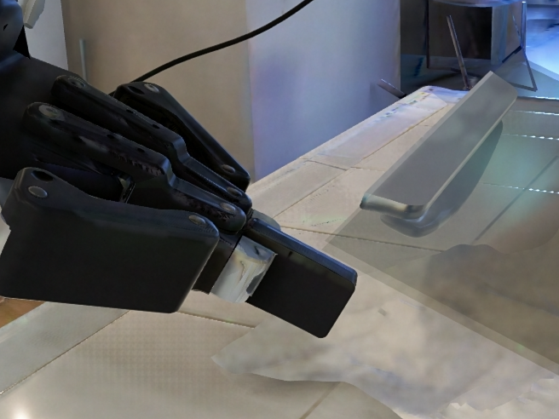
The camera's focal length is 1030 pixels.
**Less than 20 centimetres between the lens and the spot at pixel 492,394? Answer in JSON.**
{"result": false}

**How long would a straight line from the spot at pixel 2,31 to the spot at pixel 203,404 be, in centimeters? Answer in JSON.**
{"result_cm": 15.6}

**Find the depth of the spot at pixel 256,226. I need it in centimeters. Answer in JSON.**
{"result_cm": 30.4}

